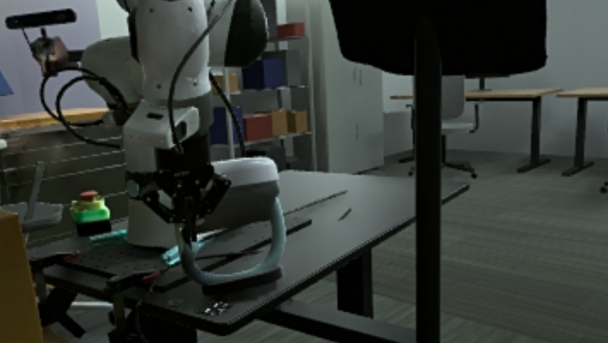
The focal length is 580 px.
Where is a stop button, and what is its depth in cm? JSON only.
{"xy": [83, 216], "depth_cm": 131.1}
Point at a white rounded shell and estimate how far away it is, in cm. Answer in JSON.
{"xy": [249, 174], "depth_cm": 88.5}
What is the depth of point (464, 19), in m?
0.66
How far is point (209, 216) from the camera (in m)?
0.89
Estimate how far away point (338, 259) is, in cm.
105.6
